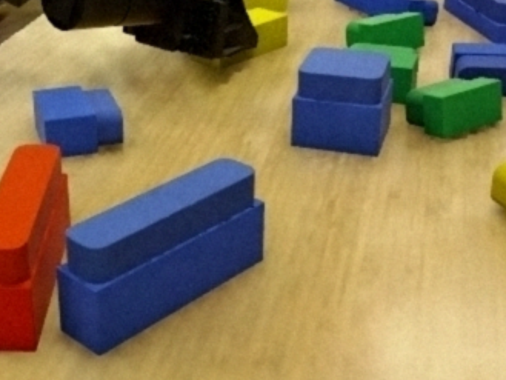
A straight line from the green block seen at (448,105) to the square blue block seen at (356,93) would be 3 inches long.
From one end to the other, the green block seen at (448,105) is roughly 3 inches.
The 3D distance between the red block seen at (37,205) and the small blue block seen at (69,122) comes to 7 inches.
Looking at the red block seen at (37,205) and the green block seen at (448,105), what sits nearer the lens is the red block.
